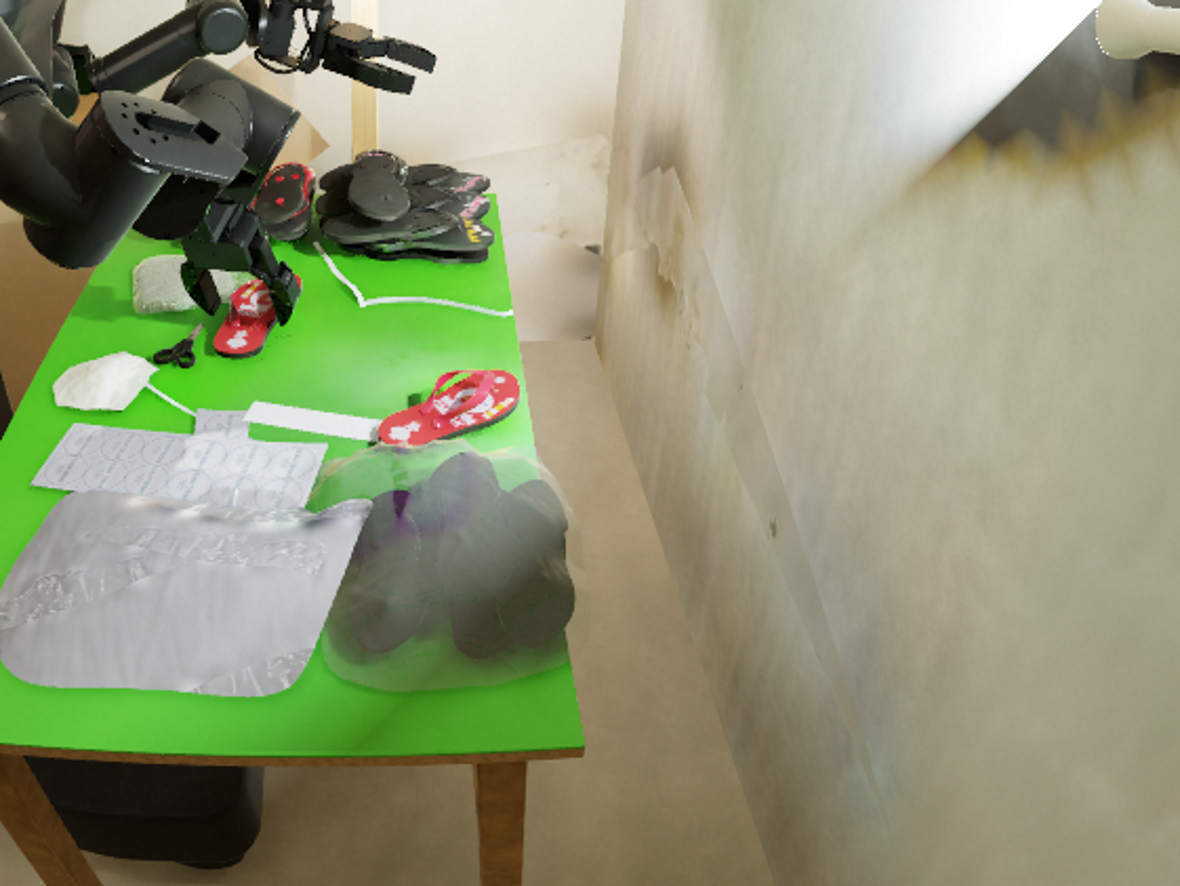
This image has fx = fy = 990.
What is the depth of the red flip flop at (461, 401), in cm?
109.7
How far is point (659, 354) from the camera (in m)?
2.123
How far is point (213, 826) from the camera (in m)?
1.206
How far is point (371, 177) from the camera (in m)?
1.347
